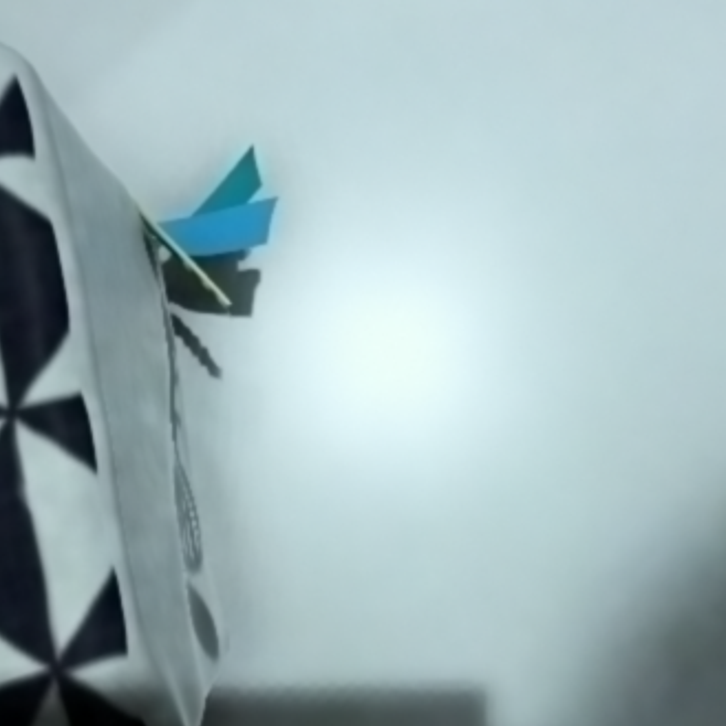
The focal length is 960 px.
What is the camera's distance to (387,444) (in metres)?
0.174

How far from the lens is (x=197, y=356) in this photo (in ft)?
0.570

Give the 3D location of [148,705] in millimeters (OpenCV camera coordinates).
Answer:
(-21, 33, 89)

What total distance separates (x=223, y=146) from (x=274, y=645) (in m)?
0.092

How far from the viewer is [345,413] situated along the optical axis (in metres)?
0.174

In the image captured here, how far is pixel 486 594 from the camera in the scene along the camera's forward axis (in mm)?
171

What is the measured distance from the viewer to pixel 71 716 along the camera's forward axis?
8.6 centimetres

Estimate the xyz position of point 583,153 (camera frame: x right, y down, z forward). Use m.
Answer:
(0.040, -0.038, 0.186)

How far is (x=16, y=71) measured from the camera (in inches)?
3.76

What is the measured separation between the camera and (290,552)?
16.9cm

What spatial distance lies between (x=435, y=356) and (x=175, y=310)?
0.048 meters

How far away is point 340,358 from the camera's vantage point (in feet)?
0.577

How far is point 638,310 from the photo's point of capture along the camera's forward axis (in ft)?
0.596

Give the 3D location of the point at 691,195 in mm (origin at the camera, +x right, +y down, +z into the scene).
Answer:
(60, -30, 186)
